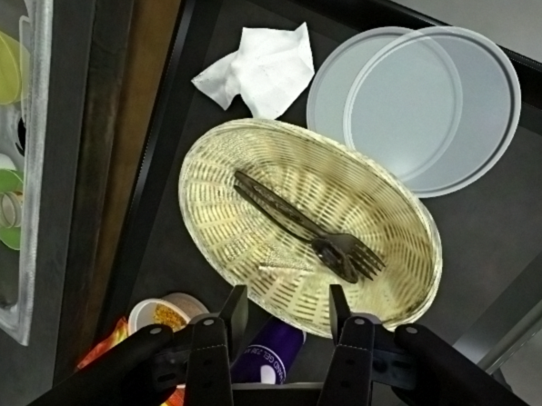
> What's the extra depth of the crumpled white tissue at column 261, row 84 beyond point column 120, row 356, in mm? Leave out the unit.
165
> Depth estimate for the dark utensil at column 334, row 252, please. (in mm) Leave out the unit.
260
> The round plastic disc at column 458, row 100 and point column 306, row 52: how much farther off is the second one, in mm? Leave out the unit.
55
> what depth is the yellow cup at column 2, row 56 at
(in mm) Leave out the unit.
573
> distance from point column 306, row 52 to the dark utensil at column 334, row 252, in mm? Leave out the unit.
181
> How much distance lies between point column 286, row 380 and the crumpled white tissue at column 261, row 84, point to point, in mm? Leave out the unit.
329
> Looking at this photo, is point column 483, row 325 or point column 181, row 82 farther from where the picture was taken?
point column 181, row 82
